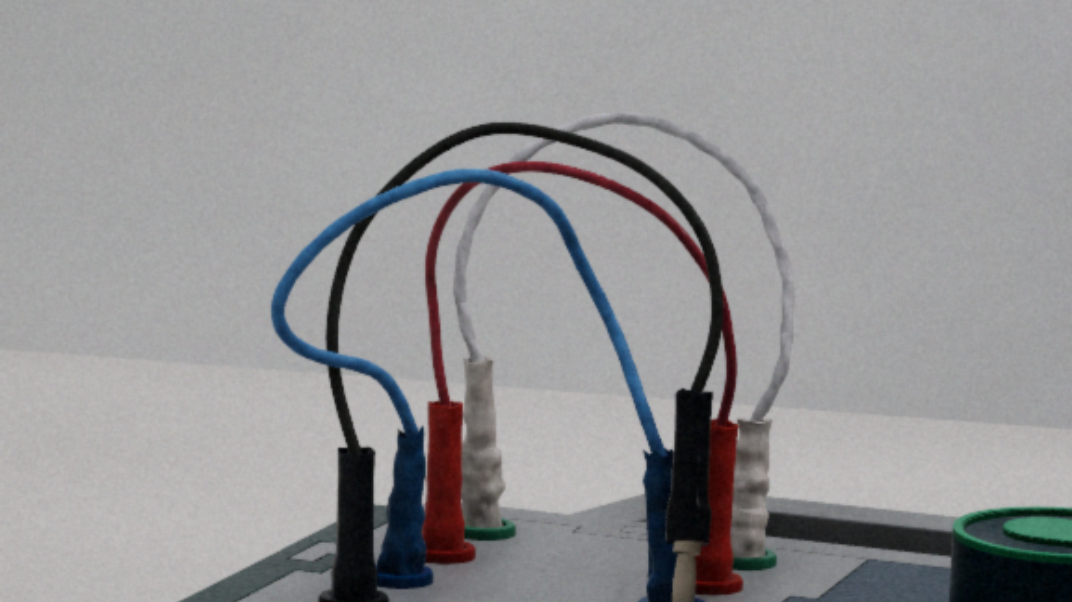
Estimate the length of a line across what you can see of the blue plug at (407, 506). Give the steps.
Actual span ~ 2.8 cm
Endpoints: (399, 575), (417, 436)
Span in pixels = sqrt((417 - 399)**2 + (575 - 436)**2) = 140 px
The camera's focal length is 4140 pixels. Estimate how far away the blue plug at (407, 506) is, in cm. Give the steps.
Distance = focal length * actual span / span in pixels = 4140 * 2.8 / 140 = 82.8 cm
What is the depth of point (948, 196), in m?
1.40
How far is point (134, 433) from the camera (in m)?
1.33
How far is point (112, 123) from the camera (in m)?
1.46
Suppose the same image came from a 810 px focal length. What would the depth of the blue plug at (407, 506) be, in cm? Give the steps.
Distance = focal length * actual span / span in pixels = 810 * 2.8 / 140 = 16.2 cm
